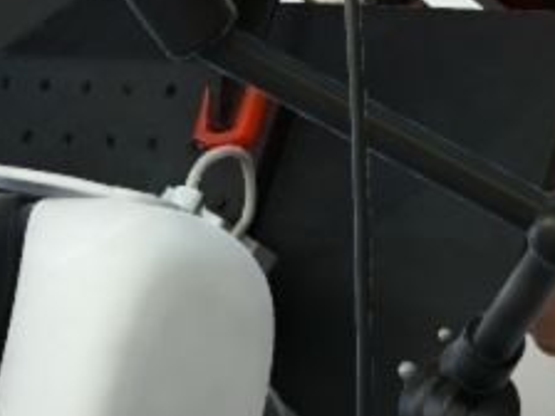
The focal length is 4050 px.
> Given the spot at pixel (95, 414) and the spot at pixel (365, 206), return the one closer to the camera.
spot at pixel (365, 206)
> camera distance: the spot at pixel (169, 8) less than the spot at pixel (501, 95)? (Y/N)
Y
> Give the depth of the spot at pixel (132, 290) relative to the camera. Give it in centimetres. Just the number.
151
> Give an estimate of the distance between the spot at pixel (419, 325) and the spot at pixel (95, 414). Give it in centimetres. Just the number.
18
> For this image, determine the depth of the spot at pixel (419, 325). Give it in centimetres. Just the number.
162
